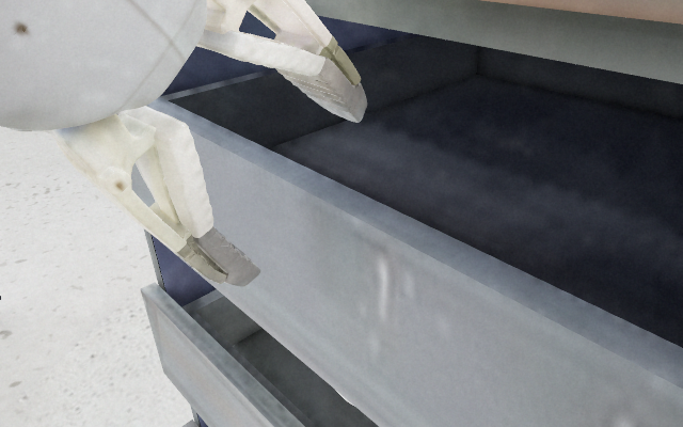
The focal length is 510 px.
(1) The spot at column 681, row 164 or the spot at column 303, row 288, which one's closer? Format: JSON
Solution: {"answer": "spot at column 303, row 288"}
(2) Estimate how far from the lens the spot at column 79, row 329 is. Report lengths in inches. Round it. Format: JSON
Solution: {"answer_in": 49}
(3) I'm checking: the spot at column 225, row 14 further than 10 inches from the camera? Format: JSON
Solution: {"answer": false}
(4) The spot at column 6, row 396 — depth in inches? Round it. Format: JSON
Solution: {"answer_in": 42}
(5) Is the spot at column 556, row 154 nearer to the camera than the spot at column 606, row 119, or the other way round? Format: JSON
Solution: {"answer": "spot at column 556, row 154"}
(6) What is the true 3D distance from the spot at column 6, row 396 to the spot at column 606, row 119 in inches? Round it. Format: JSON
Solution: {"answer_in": 48}
